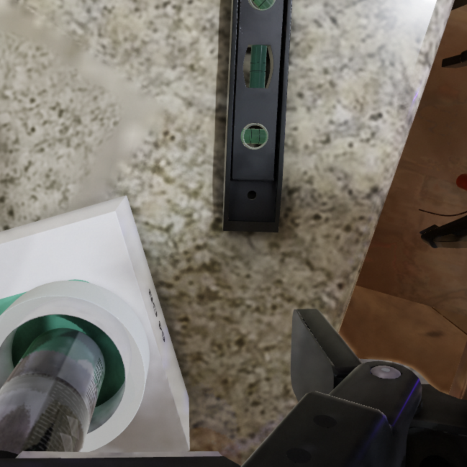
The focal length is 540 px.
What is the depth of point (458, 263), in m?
1.257
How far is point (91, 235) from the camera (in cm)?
33.2
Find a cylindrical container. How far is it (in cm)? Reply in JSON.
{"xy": [29, 400], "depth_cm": 25.2}
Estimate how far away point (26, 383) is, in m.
0.269
